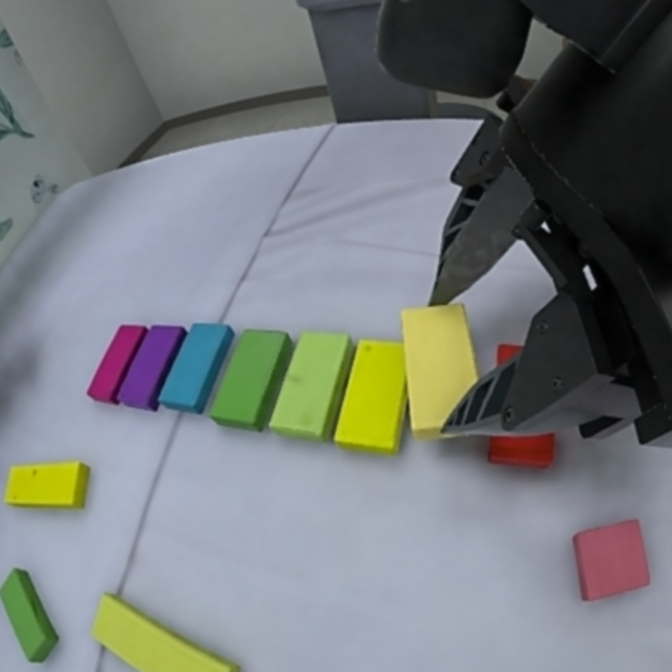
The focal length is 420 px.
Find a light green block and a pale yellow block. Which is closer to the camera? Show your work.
Light green block: pixel (313, 411), depth: about 20.9 cm
Pale yellow block: pixel (442, 358), depth: about 17.4 cm
Compare the depths: 17.4 < 20.9
Answer: pale yellow block
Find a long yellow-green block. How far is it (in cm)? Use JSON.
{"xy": [188, 671], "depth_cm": 14.9}
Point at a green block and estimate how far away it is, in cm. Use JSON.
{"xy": [33, 632], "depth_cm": 15.8}
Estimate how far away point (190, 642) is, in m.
0.16
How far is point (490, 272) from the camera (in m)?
0.25
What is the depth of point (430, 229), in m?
0.28
